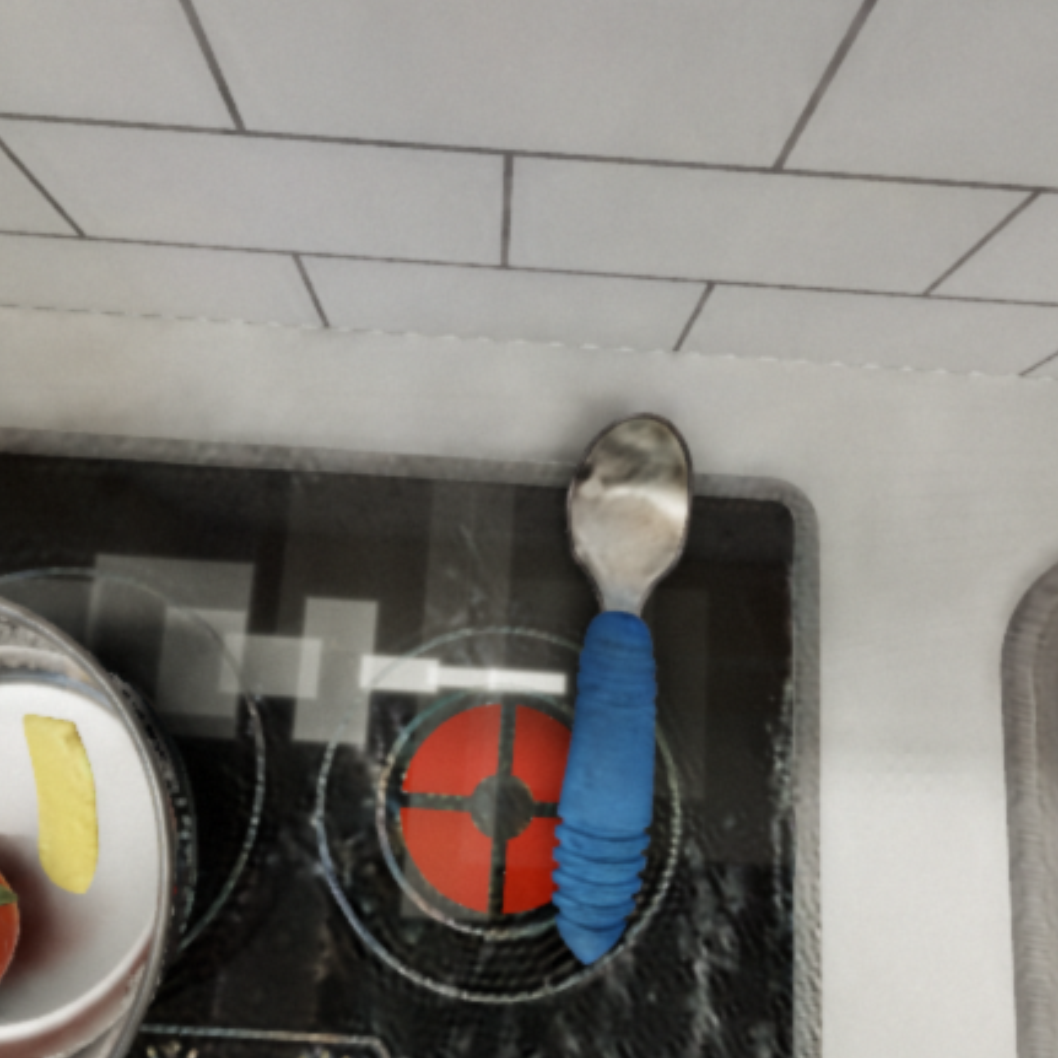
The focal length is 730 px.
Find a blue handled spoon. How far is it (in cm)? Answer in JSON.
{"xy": [617, 740], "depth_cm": 17.1}
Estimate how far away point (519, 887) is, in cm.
18.1
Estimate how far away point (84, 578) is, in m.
0.190
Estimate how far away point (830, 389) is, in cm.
20.5
